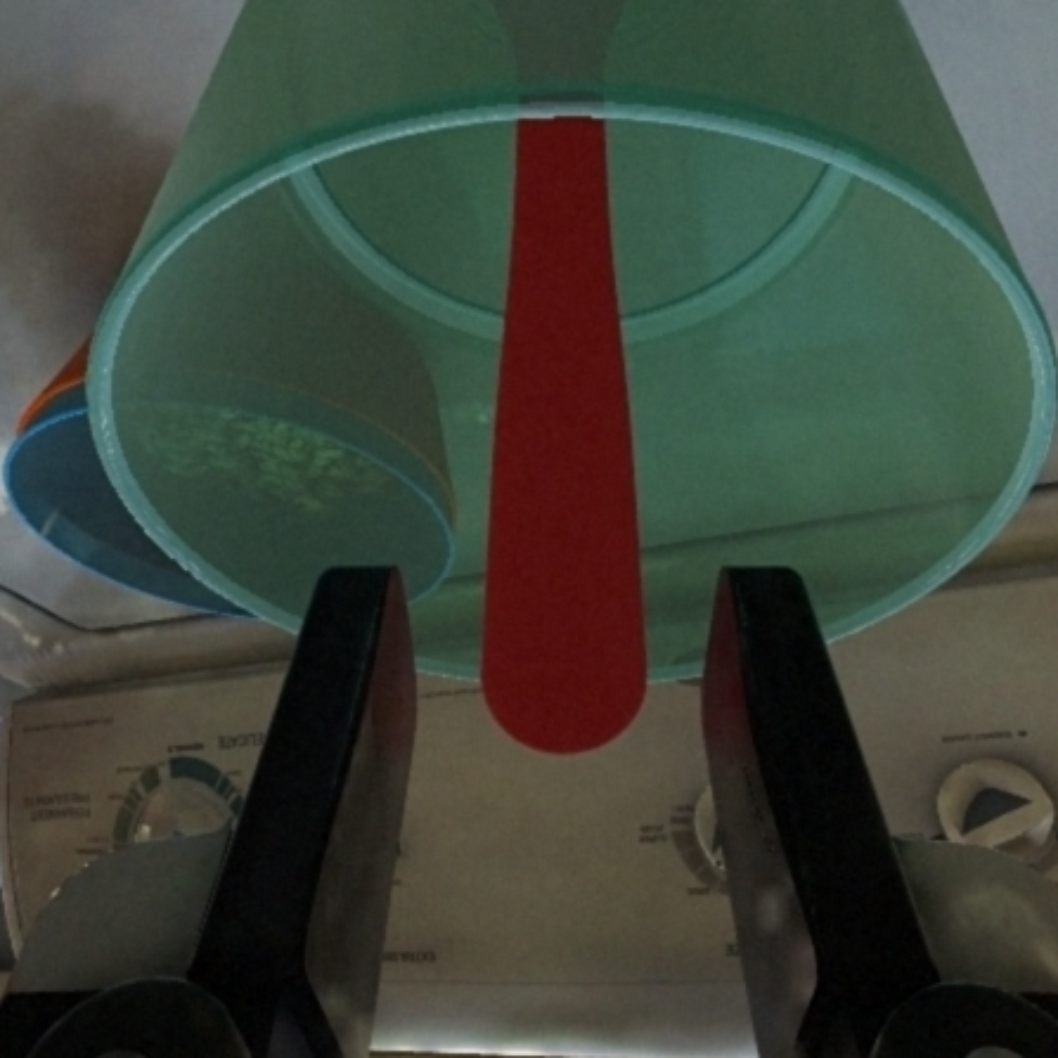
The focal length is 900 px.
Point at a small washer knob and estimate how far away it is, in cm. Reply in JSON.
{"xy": [990, 817], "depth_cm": 32.6}
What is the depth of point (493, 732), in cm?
41.0
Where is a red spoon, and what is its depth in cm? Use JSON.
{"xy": [585, 680], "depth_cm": 11.2}
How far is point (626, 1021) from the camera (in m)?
0.40
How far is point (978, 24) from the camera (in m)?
0.18
